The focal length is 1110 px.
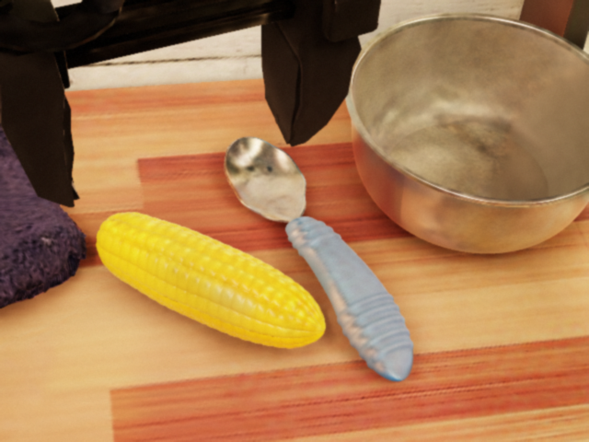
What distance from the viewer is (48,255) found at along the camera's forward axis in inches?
16.40

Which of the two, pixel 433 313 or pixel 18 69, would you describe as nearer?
pixel 18 69

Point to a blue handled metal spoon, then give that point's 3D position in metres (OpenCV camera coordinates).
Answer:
(357,296), at (0.024, 0.028, 0.417)

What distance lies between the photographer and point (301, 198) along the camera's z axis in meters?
0.467

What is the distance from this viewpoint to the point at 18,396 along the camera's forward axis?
0.396m

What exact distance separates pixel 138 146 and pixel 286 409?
0.148 metres

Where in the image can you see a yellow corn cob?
[229,284]

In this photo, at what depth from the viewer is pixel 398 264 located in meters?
0.451

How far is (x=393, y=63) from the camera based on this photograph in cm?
49.1

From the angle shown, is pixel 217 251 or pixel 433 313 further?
pixel 433 313

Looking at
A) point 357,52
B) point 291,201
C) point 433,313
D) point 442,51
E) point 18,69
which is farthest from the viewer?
point 442,51

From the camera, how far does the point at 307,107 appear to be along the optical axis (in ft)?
0.910

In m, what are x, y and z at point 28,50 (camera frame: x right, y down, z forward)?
(-0.054, -0.034, 0.224)

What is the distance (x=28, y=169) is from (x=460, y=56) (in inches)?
11.43

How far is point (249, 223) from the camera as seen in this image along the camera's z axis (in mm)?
461

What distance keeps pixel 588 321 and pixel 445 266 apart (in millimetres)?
60

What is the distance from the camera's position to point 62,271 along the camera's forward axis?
430 millimetres

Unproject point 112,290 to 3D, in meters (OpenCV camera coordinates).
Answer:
(-0.071, 0.027, 0.432)

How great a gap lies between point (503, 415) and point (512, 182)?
12.1cm
